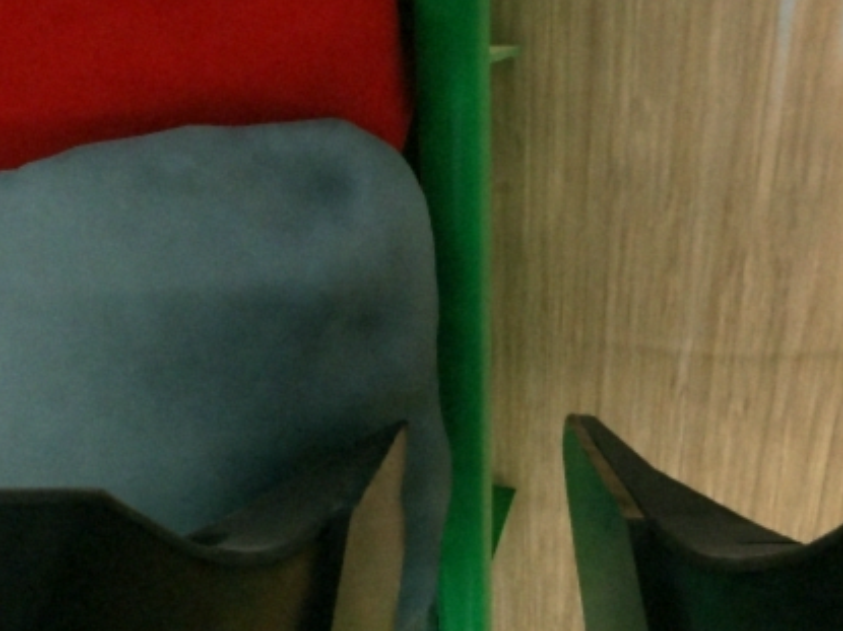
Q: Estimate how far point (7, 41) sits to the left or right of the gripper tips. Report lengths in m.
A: Left 0.068 meters
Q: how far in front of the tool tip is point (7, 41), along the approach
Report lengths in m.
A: 0.012 meters
